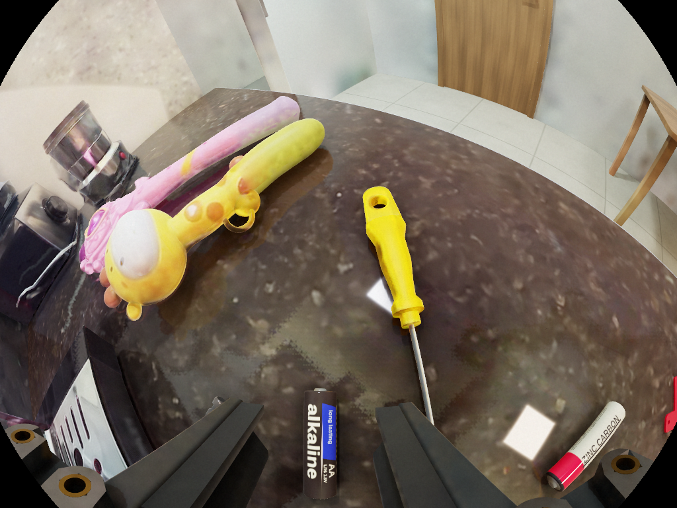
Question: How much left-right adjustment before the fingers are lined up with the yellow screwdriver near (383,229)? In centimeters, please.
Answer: The arm's lateral step to align the jaws with the yellow screwdriver near (383,229) is 2.9 cm to the right.

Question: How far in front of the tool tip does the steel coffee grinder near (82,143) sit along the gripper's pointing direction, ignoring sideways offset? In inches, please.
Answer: Looking down the gripper's axis, the fingertips are behind the steel coffee grinder near (82,143) by 4.5 in.

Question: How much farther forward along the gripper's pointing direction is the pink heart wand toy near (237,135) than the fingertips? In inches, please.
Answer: Along where the gripper points, the separation between its tips and the pink heart wand toy near (237,135) is 4.3 in.

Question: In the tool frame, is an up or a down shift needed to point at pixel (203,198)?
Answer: To aim directly at pixel (203,198), the end effector must shift, in its own frame, up.

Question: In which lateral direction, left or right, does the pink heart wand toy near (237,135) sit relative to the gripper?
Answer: In the photo, the pink heart wand toy near (237,135) is found to the left of the gripper.

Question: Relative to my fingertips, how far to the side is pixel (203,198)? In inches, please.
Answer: To be in line with pixel (203,198), the fingertips should slide 3.2 in to the left.

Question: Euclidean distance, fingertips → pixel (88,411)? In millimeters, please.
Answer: From the fingertips, the distance to pixel (88,411) comes to 140 mm.

